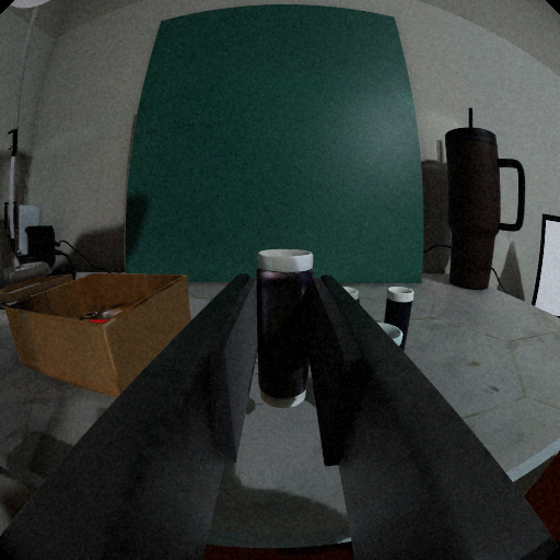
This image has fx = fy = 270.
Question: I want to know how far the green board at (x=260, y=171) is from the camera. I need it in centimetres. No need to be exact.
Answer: 39

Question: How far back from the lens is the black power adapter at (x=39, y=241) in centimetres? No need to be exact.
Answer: 43

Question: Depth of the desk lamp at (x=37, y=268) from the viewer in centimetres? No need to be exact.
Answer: 39

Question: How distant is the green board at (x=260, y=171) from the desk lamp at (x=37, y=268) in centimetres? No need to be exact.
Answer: 50

